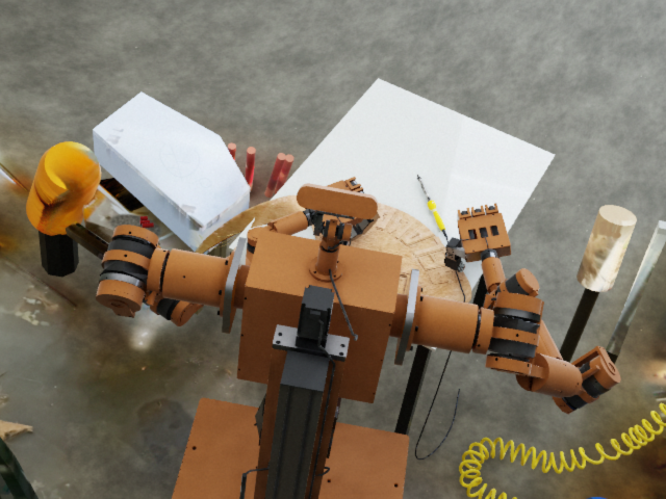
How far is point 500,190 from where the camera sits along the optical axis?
3236 mm

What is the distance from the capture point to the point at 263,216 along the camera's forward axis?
304.7 centimetres

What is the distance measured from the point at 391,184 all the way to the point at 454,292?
0.431 meters

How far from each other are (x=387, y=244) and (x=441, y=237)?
0.525 ft

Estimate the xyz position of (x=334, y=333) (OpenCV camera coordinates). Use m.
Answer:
(0.003, 0.167, 2.242)

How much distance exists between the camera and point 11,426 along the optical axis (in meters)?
3.290

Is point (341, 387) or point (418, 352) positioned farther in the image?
point (418, 352)

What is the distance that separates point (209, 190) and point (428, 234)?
0.655 meters

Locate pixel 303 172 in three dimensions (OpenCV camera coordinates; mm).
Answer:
(-84, -220, 3193)

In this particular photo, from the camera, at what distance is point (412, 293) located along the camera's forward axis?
224.1 cm

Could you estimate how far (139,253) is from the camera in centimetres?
228.2

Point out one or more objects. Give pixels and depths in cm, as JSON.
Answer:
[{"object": "white rectangular block", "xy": [178, 167], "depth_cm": 330.0}]

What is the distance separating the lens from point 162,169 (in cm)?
328.6

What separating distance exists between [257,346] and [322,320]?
12.25 inches

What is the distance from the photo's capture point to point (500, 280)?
8.974ft

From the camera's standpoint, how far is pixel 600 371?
246.8 cm

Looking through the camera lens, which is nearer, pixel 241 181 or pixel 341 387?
pixel 341 387

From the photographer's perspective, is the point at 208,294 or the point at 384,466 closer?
the point at 208,294
